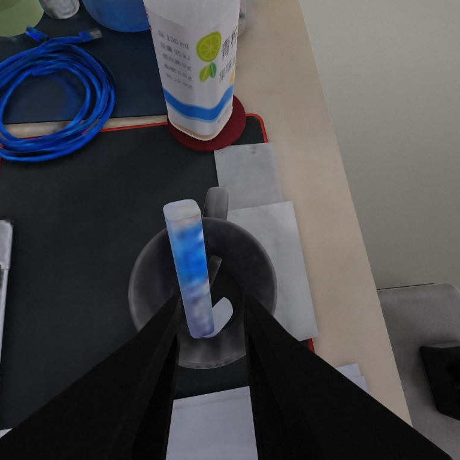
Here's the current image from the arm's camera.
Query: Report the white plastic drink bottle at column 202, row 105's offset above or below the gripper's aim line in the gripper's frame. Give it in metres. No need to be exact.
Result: 0.06 m up.
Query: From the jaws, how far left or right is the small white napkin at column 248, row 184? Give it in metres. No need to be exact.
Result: 0.04 m right.
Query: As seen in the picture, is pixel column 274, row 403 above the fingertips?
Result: No.
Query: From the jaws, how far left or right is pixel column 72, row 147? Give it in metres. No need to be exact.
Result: 0.15 m left.
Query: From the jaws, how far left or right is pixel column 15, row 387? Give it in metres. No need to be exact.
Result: 0.16 m left.
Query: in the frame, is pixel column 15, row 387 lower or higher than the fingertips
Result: Lower.
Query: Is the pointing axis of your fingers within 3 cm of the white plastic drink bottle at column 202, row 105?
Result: No.
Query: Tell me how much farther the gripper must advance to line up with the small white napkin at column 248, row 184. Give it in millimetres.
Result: About 191 mm.
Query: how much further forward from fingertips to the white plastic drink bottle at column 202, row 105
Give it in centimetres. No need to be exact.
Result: About 18 cm.
